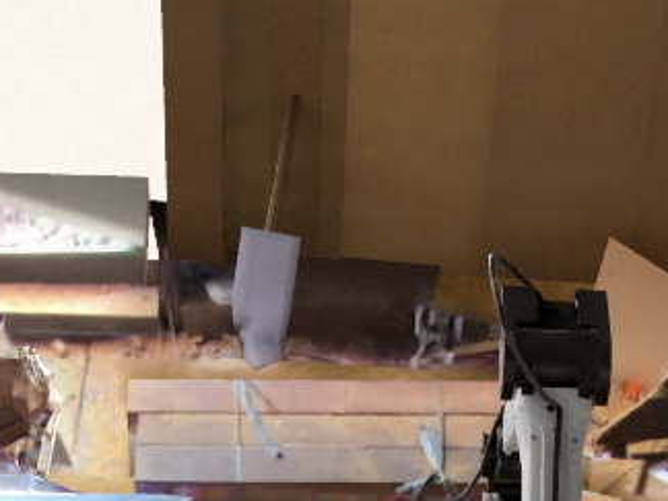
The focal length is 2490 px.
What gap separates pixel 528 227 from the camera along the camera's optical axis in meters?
3.367

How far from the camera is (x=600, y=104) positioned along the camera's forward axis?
3217mm

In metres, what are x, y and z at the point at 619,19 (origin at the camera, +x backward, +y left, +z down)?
(-3.127, -0.355, -0.287)

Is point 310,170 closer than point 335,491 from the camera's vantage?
No

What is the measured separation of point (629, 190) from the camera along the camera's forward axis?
10.848 ft

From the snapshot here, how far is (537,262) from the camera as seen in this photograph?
3.407 meters

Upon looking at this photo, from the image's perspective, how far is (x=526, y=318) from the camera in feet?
6.998

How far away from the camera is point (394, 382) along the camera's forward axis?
3.137 m

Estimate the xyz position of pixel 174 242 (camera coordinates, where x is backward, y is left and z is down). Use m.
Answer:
(-3.412, 0.219, -0.011)

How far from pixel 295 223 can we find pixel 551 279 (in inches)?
14.08

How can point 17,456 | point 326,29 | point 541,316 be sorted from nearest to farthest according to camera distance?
point 541,316 < point 17,456 < point 326,29

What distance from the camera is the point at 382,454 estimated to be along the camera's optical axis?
3036 millimetres

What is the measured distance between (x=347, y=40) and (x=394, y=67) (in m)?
0.075

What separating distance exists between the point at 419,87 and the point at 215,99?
265 millimetres

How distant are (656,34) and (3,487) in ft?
3.279

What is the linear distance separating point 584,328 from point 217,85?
45.18 inches

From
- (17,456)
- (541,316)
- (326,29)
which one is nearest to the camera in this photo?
(541,316)

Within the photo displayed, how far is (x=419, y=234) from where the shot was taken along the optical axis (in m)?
3.403

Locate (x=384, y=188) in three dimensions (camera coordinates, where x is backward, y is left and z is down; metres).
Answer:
(-3.356, -0.068, -0.083)

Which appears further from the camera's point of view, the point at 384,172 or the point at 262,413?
the point at 384,172

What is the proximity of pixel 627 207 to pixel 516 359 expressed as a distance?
1296 millimetres

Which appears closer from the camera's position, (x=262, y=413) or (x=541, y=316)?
(x=541, y=316)

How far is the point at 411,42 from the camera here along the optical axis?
319.1cm
